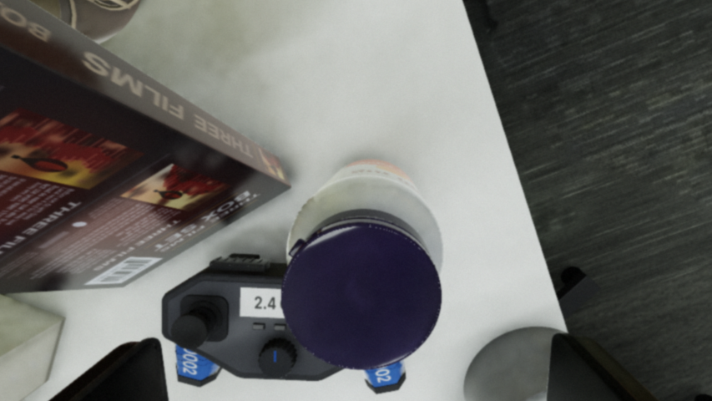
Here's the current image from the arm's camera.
forward fingertip travel left to the point at <250, 361> ... 7 centimetres
the point at <236, 289> left/right from fingers ... left: 8 centimetres
the point at <250, 361> alignment move from the gripper's centerline ... left: 7 centimetres / down: 7 centimetres
forward fingertip travel left to the point at <236, 289> ... 8 centimetres
